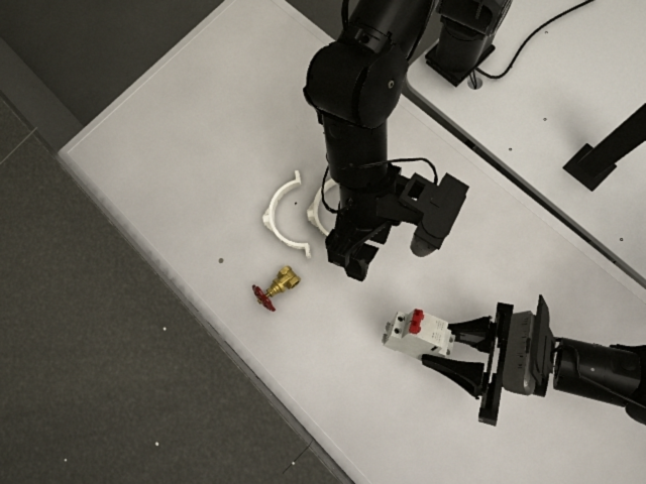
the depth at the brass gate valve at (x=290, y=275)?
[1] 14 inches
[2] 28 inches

[2]

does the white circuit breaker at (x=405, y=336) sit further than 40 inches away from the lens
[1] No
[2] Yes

[1]

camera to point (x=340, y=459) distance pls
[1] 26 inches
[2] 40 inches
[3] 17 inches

[1]

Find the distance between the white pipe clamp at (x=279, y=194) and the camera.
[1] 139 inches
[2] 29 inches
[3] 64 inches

[2]

